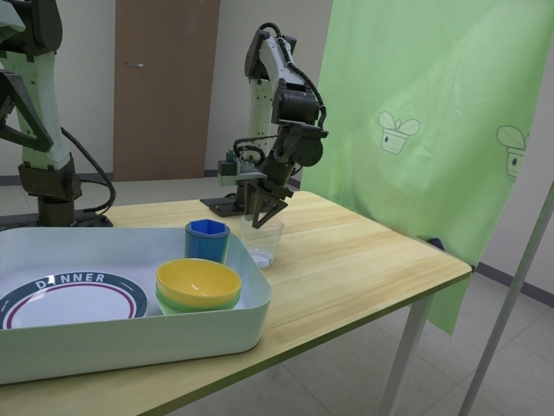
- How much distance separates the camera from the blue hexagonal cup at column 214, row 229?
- 65.5 cm
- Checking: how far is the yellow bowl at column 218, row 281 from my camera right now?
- 57.7 cm
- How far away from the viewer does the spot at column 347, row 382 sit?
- 151.1 cm
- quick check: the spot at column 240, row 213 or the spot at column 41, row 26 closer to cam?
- the spot at column 41, row 26
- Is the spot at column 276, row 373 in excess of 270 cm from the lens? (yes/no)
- no
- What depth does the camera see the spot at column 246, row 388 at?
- 140.2 cm
